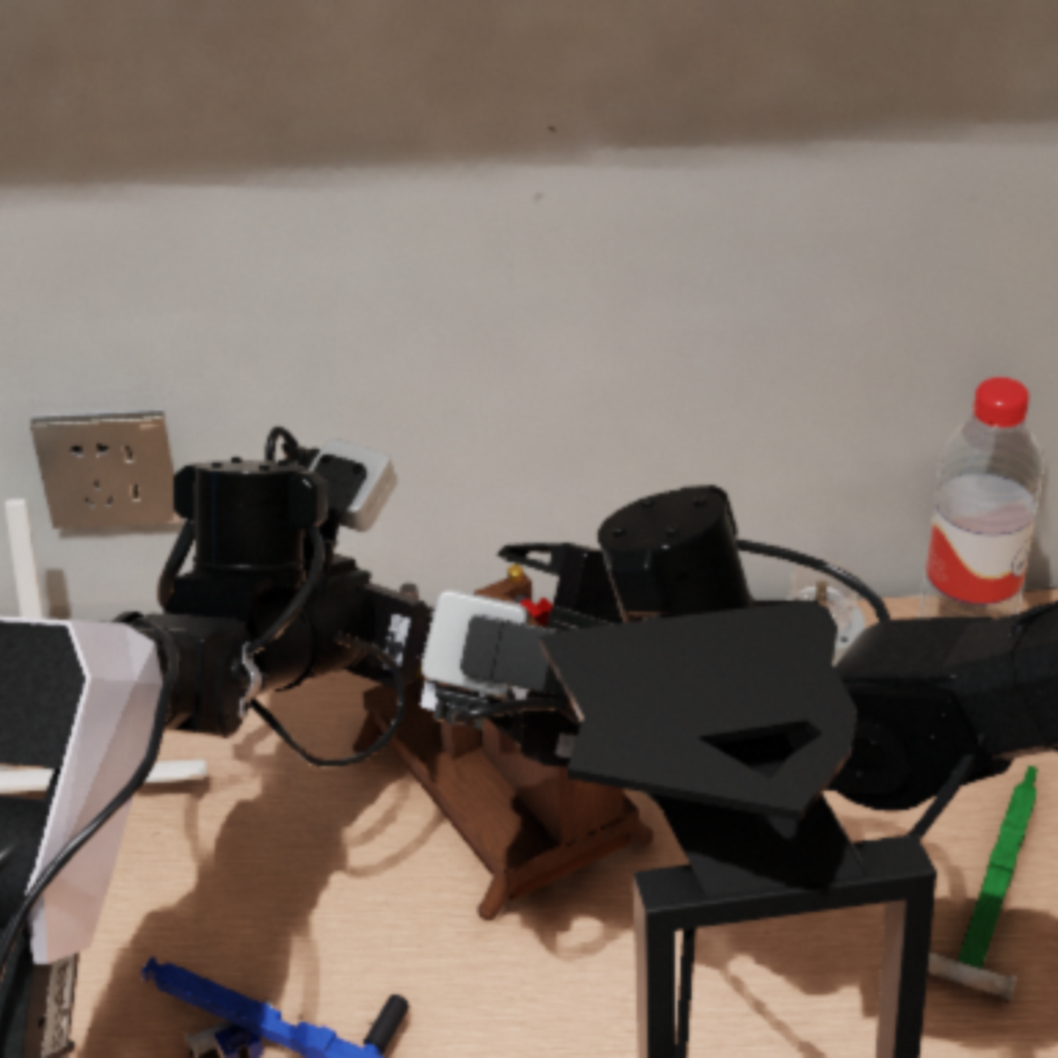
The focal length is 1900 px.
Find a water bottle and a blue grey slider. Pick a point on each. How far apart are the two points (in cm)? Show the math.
Water bottle: at (979, 541), depth ≈ 117.0 cm
Blue grey slider: at (205, 1040), depth ≈ 104.8 cm
Difference in the image plane ≈ 54.0 cm
Depth difference = 117.0 - 104.8 = 12.2 cm
Straight-line distance = √(difference in the image plane² + depth difference²) = √(54.0² + 12.2²) = 55.4 cm
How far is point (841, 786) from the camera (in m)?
0.784
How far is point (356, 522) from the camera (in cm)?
102.8
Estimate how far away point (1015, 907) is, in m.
1.094
